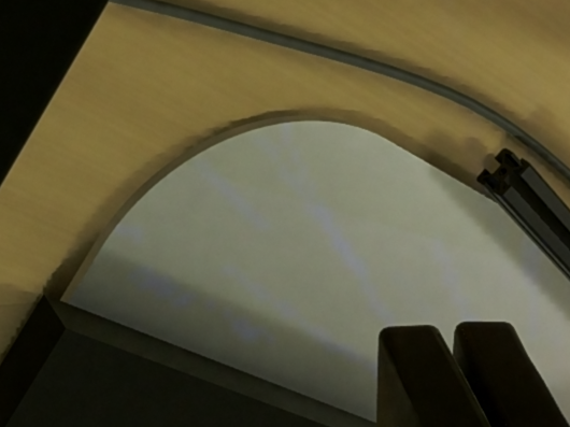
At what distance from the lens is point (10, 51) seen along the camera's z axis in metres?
0.370

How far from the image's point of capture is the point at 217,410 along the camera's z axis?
54.0 centimetres

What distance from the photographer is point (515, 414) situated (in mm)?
141

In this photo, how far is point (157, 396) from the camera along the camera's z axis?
522mm

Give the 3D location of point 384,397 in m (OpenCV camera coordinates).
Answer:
(0.012, 0.023, 0.163)

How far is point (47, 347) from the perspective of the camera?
19.33 inches

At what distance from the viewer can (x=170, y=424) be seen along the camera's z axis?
53.2cm

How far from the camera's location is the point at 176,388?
0.525 meters

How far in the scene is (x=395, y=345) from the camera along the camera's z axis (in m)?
0.160

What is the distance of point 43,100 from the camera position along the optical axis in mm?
382
